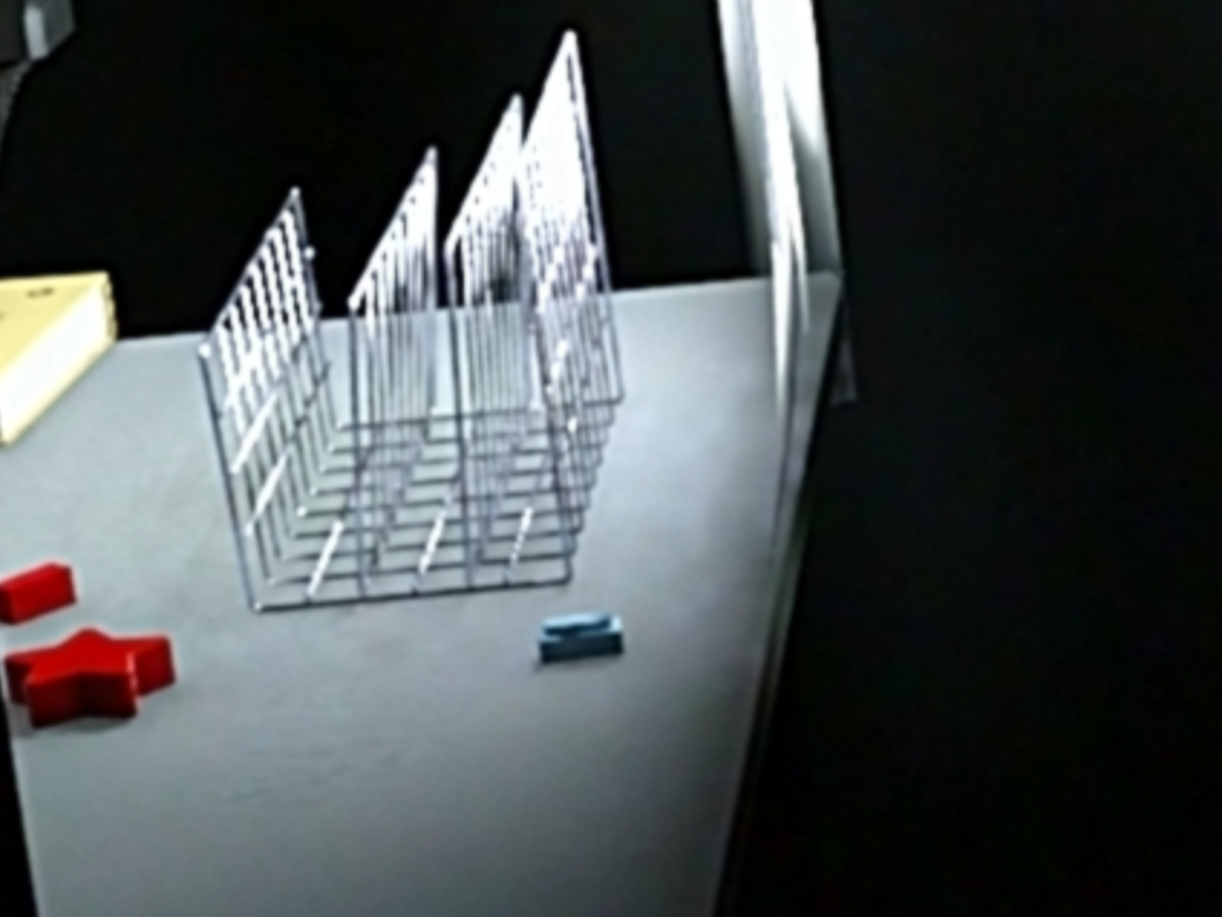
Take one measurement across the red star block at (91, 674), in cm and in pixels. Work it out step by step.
Real span ~ 6.1 cm
Opposite edges: (6, 686), (172, 664)
Span in the image = sqrt((172 - 6)**2 + (686 - 664)**2) = 167 px
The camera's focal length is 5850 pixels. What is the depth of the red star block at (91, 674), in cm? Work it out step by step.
Depth = focal length * real span / span in the image = 5850 * 6.1 / 167 = 213.7 cm
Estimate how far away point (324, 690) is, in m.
2.08
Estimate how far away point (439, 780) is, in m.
1.97
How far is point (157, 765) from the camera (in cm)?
202.5
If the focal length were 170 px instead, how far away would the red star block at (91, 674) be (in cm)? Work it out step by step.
Depth = focal length * real span / span in the image = 170 * 6.1 / 167 = 6.2 cm
